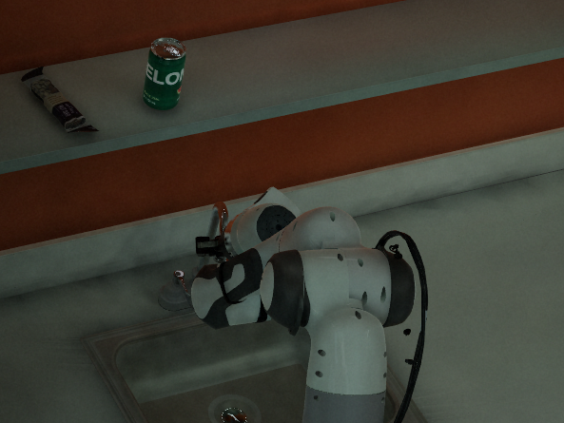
Measured from the camera, the wrapped snack at <38, 84> is 3.89m away.
The estimated depth of the spot at <108, 309> from the camera is 4.31m.
Checking the spot at <554, 134> against the green drink can at <161, 67>, the one with less depth is the green drink can at <161, 67>.
